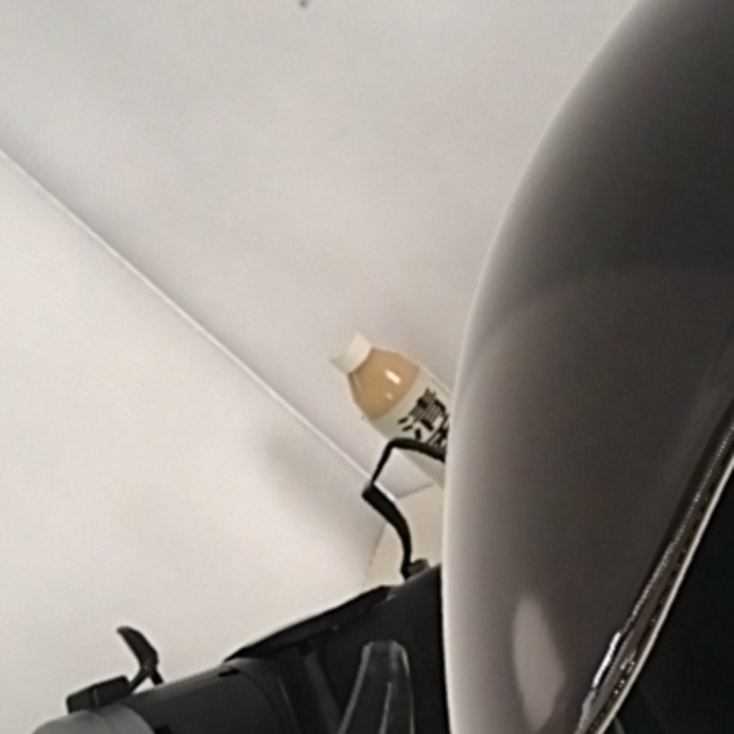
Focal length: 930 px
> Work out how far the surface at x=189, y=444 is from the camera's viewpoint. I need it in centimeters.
About 82.7 cm.
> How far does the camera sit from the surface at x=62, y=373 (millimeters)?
That's 773 mm.
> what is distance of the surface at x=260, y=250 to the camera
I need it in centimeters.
Looks like 78.0 cm.
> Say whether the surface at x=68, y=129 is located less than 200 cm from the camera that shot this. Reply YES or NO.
YES.
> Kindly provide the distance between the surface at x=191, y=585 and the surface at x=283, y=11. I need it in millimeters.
That's roughly 455 mm.
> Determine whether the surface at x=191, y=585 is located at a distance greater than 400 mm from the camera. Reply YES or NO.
YES.
